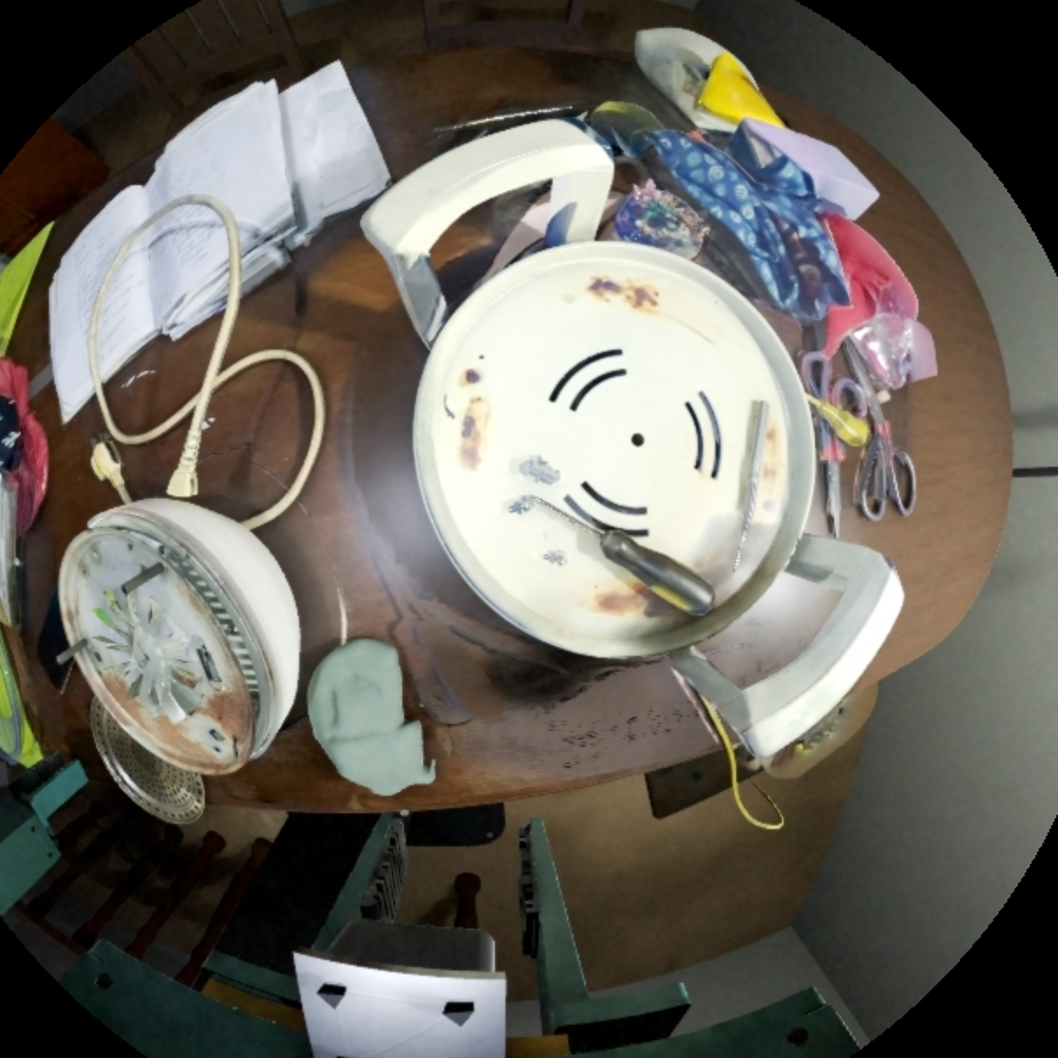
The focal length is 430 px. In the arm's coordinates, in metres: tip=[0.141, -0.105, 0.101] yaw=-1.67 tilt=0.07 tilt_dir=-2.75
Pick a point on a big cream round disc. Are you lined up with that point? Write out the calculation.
Big cream round disc: at (509, 418)
Going straight down, the gripper lands at: (473, 661)
Gap right in the picture ≈ 0.026 m
Gap up in the picture ≈ 0.170 m
Picture right, in the arm's axes = (cos(yaw), sin(yaw)) = (cos(-1.67), sin(-1.67)) = (-0.099, -0.995)
Picture up, in the arm's axes = (-sin(yaw), cos(yaw)) = (0.995, -0.099)
Move = gap right × picture right + gap up × picture up = 0.026 × (-0.099, -0.995) + 0.170 × (0.995, -0.099) = (0.167, -0.043) m
Target = tip + move = (0.141, -0.105) + (0.167, -0.043) = (0.308, -0.148) m
Distance to move = √(0.167² + (-0.043)²) = 0.172 m
Lined up (within 0.02 m)? 0.172 ≥ 0.02, so no
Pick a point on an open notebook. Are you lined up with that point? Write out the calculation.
Open notebook: at (326, 186)
Going straight down, the gripper lands at: (473, 661)
Gap right in the picture ≈ -0.126 m
Gap up in the picture ≈ 0.394 m
Picture right, in the arm's axes = (cos(yaw), sin(yaw)) = (cos(-1.67), sin(-1.67)) = (-0.099, -0.995)
Picture up, in the arm's axes = (-sin(yaw), cos(yaw)) = (0.995, -0.099)
Move = gap right × picture right + gap up × picture up = -0.126 × (-0.099, -0.995) + 0.394 × (0.995, -0.099) = (0.405, 0.086) m
Target = tip + move = (0.141, -0.105) + (0.405, 0.086) = (0.546, -0.019) m
Distance to move = √(0.405² + 0.086²) = 0.414 m
Lined up (within 0.02 m)? 0.414 ≥ 0.02, so no
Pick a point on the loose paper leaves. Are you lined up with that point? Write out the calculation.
Loose paper leaves: at (177, 327)
Going straight down, the gripper lands at: (473, 661)
Gap right in the picture ≈ -0.259 m
Gap up in the picture ≈ 0.279 m
Picture right, in the arm's axes = (cos(yaw), sin(yaw)) = (cos(-1.67), sin(-1.67)) = (-0.099, -0.995)
Picture up, in the arm's axes = (-sin(yaw), cos(yaw)) = (0.995, -0.099)
Move = gap right × picture right + gap up × picture up = -0.259 × (-0.099, -0.995) + 0.279 × (0.995, -0.099) = (0.303, 0.230) m
Target = tip + move = (0.141, -0.105) + (0.303, 0.230) = (0.444, 0.125) m
Distance to move = √(0.303² + 0.230²) = 0.380 m
Lined up (within 0.02 m)? 0.380 ≥ 0.02, so no
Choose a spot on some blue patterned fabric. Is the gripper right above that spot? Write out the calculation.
Blue patterned fabric: at (798, 275)
Going straight down, the gripper lands at: (473, 661)
Gap right in the picture ≈ 0.262 m
Gap up in the picture ≈ 0.308 m
Picture right, in the arm's axes = (cos(yaw), sin(yaw)) = (cos(-1.67), sin(-1.67)) = (-0.099, -0.995)
Picture up, in the arm's axes = (-sin(yaw), cos(yaw)) = (0.995, -0.099)
Move = gap right × picture right + gap up × picture up = 0.262 × (-0.099, -0.995) + 0.308 × (0.995, -0.099) = (0.281, -0.291) m
Target = tip + move = (0.141, -0.105) + (0.281, -0.291) = (0.422, -0.396) m
Distance to move = √(0.281² + (-0.291)²) = 0.405 m
Lined up (within 0.02 m)? 0.405 ≥ 0.02, so no
